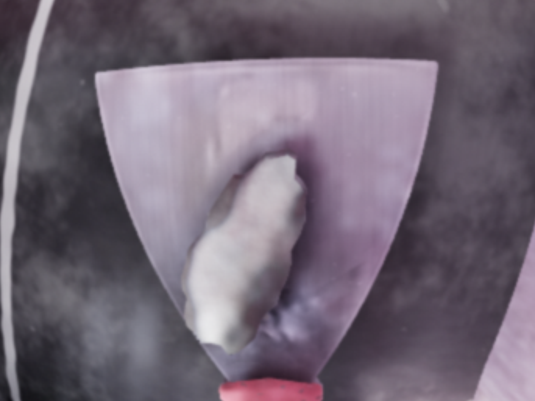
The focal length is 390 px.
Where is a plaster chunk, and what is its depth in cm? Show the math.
Position in the image: (226, 258)
Edge pixels: (204, 230), (291, 264)
Apparent size = √((291 - 204)² + (264 - 230)²) = 93 px
Actual size ≈ 2.3 cm
Depth = focal length · actual size / apparent size = 390 · 2.3 / 93 = 9.6 cm
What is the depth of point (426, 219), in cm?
14.1
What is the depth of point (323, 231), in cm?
10.2
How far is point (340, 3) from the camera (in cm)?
12.9
